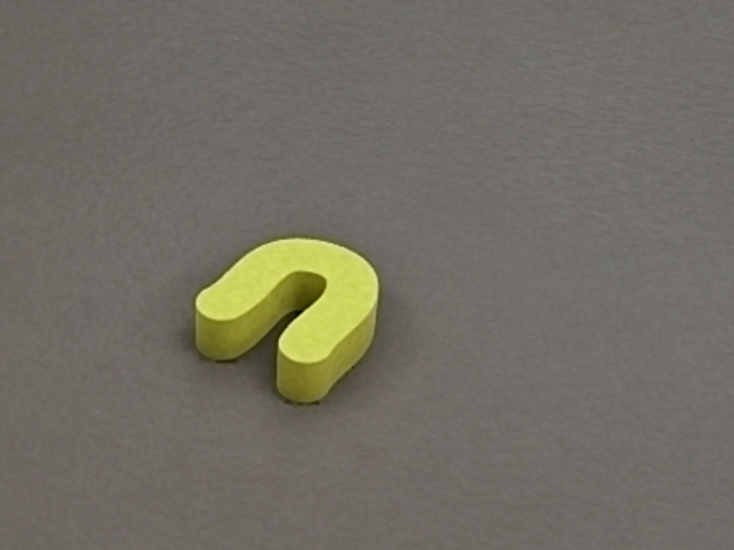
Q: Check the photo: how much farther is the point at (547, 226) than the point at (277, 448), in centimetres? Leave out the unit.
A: 4.2
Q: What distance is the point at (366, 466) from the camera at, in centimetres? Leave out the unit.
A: 17.4
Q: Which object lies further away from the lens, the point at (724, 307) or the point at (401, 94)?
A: point at (401, 94)
